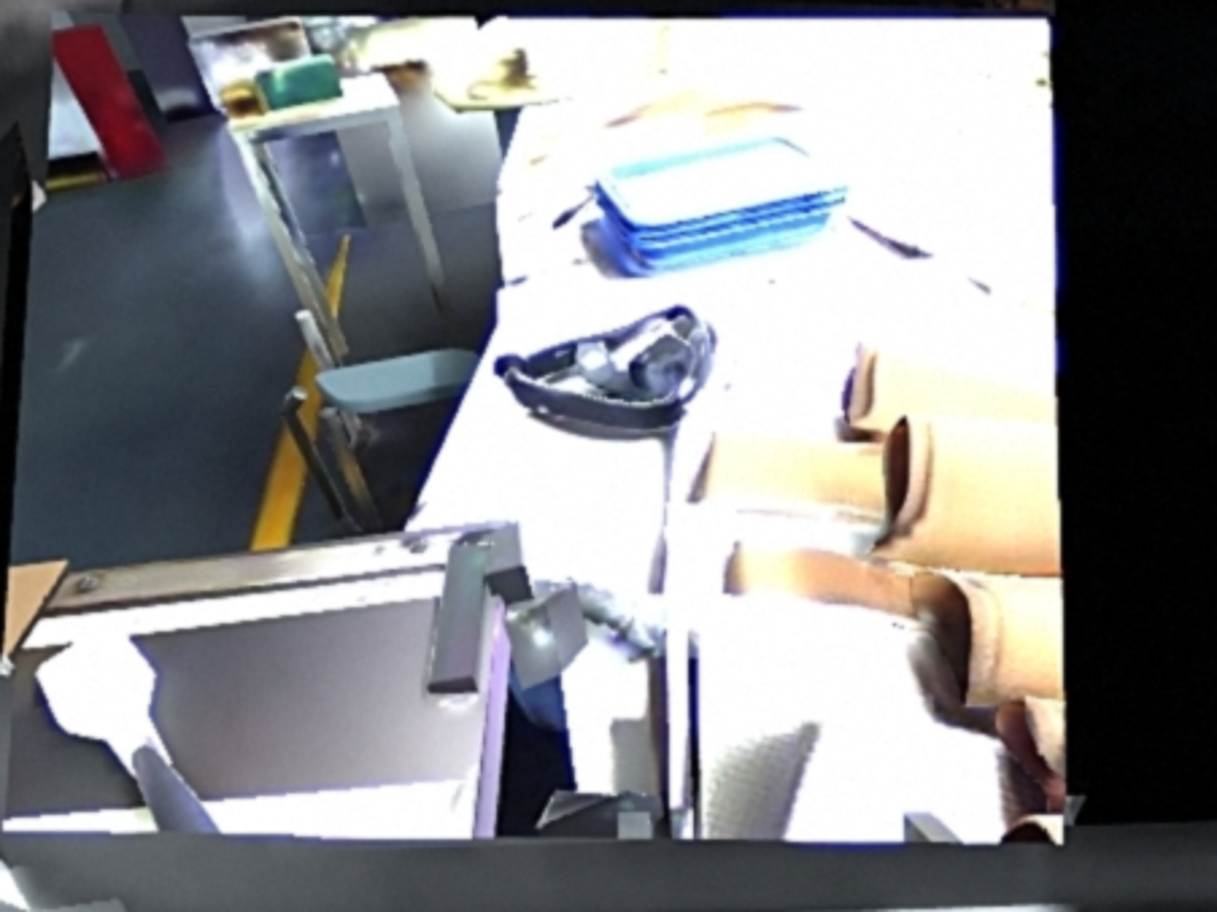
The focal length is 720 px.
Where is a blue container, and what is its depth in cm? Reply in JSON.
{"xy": [797, 219], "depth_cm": 86.2}
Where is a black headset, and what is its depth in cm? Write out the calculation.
Pixel: (670, 360)
Opposite edges: (529, 407), (714, 351)
Span in pixels = √((714 - 529)² + (407 - 351)²) = 193 px
Real span ≈ 16.1 cm
Depth = focal length · real span / span in pixels = 720 · 16.1 / 193 = 60.1 cm
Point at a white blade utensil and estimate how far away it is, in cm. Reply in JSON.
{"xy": [120, 684], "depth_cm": 32.8}
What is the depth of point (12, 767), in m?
0.311
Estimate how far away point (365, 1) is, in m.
0.019
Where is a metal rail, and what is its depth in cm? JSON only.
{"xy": [71, 597], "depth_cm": 38.4}
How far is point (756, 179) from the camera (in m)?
0.878
